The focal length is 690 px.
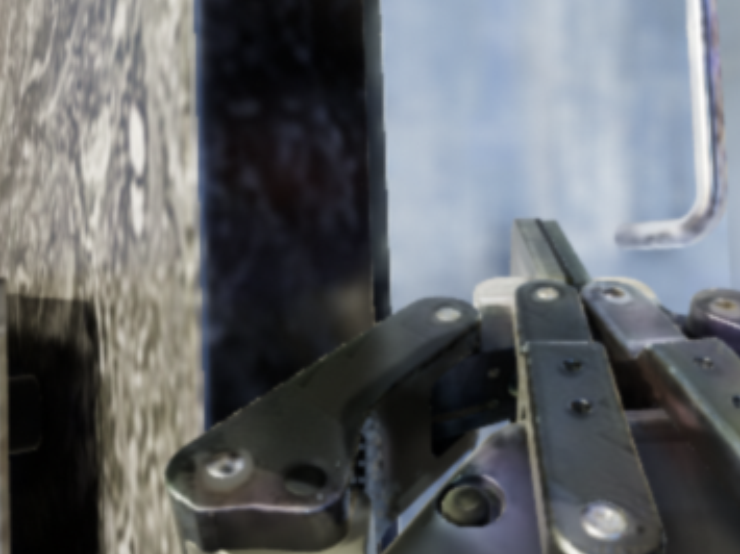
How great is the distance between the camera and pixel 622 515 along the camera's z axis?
0.07 meters

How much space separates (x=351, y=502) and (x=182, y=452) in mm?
23

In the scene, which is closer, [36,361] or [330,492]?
[330,492]

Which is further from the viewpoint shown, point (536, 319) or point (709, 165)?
point (709, 165)

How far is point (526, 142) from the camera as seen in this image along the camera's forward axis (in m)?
0.18

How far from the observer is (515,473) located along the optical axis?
0.282 ft

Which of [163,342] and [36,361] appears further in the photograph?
[36,361]

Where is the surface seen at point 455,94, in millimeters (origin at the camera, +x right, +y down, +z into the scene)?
(21, -44, 162)

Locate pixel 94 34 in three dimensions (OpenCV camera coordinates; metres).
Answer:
(-0.068, -0.061, 0.172)

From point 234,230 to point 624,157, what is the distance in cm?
12.9

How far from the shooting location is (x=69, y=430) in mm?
201

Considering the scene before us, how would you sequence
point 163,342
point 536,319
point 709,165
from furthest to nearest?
point 709,165, point 163,342, point 536,319

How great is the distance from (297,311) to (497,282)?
0.133 ft

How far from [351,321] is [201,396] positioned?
3.4cm

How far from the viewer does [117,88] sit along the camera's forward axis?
6.23 inches

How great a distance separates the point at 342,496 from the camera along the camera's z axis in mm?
83

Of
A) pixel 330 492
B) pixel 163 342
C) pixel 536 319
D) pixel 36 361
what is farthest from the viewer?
pixel 36 361

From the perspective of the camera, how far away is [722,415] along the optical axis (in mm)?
84

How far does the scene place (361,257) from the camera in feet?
0.48

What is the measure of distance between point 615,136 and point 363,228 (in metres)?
0.10

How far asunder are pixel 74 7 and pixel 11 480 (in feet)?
0.60

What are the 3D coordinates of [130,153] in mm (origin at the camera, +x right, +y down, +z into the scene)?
(-52, -28, 152)

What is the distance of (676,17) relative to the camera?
22.1 cm
